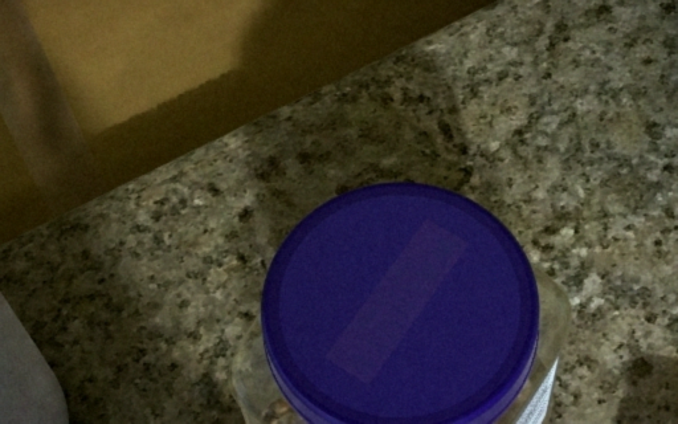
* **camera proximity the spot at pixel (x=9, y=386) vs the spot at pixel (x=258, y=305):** The spot at pixel (x=9, y=386)
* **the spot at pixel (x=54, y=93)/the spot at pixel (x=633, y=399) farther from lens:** The spot at pixel (x=54, y=93)
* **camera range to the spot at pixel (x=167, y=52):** 0.979 m
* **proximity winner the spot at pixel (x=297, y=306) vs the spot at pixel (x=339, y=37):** The spot at pixel (x=297, y=306)
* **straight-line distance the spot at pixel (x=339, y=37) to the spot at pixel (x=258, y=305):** 0.257 m
